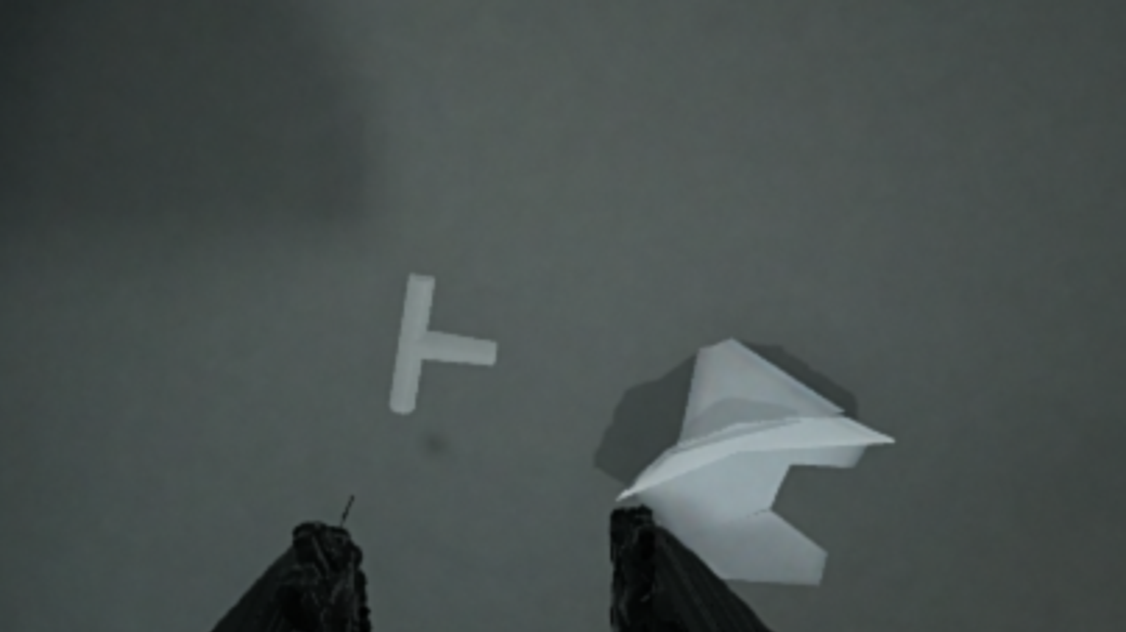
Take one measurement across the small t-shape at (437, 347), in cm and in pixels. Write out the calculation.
Actual span: about 1.2 cm
Endpoints: (399, 342), (495, 357)
Span in the image = sqrt((495 - 399)^2 + (357 - 342)^2) = 97 px
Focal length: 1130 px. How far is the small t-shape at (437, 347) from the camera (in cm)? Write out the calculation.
Depth = focal length * actual span / span in the image = 1130 * 1.2 / 97 = 14.0 cm
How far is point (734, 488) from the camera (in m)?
0.152
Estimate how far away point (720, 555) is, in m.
0.156
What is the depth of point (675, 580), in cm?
8.0
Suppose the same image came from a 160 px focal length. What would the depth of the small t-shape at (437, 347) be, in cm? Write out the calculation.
Depth = focal length * actual span / span in the image = 160 * 1.2 / 97 = 2.0 cm
